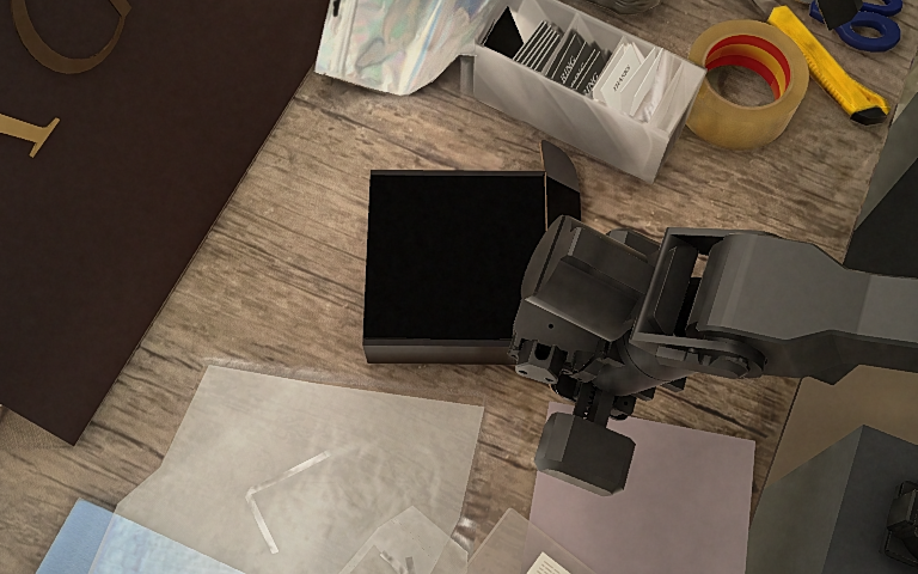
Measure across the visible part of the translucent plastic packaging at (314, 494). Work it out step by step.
Real size ≈ 25.0 cm
Opposite edges: (156, 470), (460, 516)
Size in pixels = √((460 - 156)² + (516 - 470)²) = 307 px
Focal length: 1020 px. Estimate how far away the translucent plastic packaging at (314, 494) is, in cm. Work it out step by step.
Depth = focal length · real size / size in pixels = 1020 · 25.0 / 307 = 83.1 cm
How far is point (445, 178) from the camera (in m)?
0.894
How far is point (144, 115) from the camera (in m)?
0.816
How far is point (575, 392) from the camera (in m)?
0.724
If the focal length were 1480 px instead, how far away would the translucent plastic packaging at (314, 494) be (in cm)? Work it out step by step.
Depth = focal length · real size / size in pixels = 1480 · 25.0 / 307 = 120.5 cm
